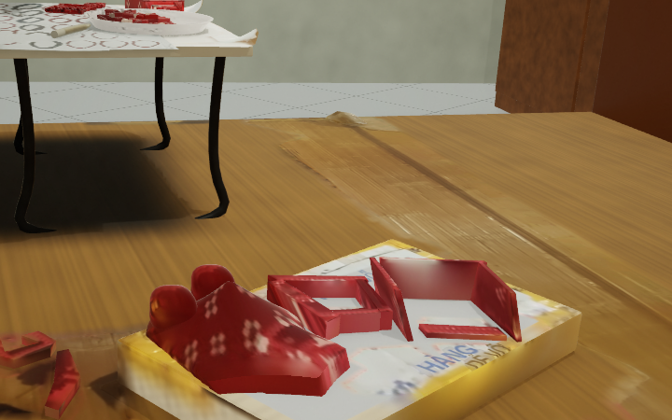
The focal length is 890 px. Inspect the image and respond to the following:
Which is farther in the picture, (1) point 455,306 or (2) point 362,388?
(1) point 455,306

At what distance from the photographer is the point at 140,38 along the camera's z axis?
1.16 metres

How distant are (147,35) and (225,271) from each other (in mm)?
458

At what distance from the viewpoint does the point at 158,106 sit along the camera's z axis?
154.6 cm

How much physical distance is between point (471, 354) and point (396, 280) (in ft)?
0.43

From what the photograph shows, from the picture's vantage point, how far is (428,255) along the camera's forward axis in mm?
1038

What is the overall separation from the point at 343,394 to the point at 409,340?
0.12 metres

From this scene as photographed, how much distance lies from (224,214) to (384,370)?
551 mm

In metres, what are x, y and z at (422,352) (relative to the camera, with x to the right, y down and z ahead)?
(0.078, 0.128, 0.803)

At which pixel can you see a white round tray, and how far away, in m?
(183, 21), 1.330 m

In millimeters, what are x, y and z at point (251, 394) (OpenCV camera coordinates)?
(-68, 148, 715)

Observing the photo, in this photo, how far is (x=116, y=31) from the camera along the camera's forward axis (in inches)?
47.21

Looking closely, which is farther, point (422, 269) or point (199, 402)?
point (422, 269)

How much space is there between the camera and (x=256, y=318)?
0.79m

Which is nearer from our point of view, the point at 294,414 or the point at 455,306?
the point at 294,414

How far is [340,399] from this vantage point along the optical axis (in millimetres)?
717

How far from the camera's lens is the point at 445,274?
90.9 centimetres

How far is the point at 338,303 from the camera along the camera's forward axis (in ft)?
2.93

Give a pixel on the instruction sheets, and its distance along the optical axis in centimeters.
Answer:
(24, 23), 122.4 centimeters
